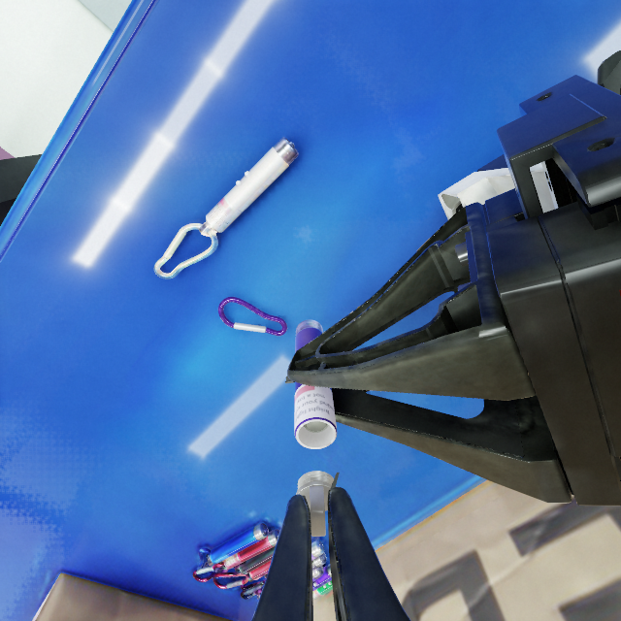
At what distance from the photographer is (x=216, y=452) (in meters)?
0.310

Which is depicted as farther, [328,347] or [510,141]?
[328,347]

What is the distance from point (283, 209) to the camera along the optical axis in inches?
8.83

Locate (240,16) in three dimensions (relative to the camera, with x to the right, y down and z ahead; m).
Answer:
(-0.034, -0.141, 0.183)

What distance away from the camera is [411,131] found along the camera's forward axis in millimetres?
207

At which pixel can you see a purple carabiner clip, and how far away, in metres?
(270, 330), 0.257 metres

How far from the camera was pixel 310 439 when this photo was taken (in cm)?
12.1

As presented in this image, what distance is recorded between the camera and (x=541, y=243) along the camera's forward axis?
0.064m

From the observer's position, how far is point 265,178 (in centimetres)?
20.5

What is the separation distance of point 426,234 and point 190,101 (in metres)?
0.151

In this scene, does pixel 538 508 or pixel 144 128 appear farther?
pixel 538 508

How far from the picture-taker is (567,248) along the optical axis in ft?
0.197

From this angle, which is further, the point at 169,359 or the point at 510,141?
the point at 169,359

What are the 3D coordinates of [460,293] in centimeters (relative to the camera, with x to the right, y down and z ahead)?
(3.3, -0.4, 8.4)

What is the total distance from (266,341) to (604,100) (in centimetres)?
22.0

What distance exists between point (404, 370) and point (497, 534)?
29.5 cm

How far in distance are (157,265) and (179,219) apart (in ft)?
0.104

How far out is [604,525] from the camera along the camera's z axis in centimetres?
25.7

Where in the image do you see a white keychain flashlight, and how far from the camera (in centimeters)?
(263,179), 20.5 centimeters

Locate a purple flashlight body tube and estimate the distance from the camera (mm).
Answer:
(309, 407), 117 mm
